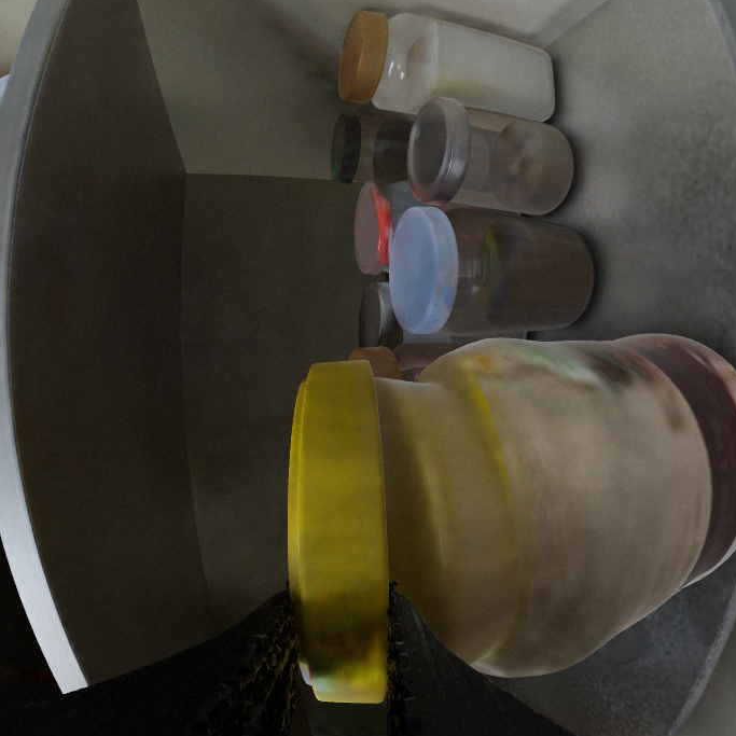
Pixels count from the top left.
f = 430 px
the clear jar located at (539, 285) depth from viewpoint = 8.6 inches.
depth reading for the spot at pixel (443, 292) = 8.0 inches.
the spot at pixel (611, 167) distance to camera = 8.1 inches.
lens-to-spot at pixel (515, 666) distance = 4.1 inches.
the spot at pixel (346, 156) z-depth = 11.8 inches.
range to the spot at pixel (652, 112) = 6.6 inches.
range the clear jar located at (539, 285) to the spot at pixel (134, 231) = 11.0 inches.
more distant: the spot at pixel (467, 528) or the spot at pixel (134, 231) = The spot at pixel (134, 231).
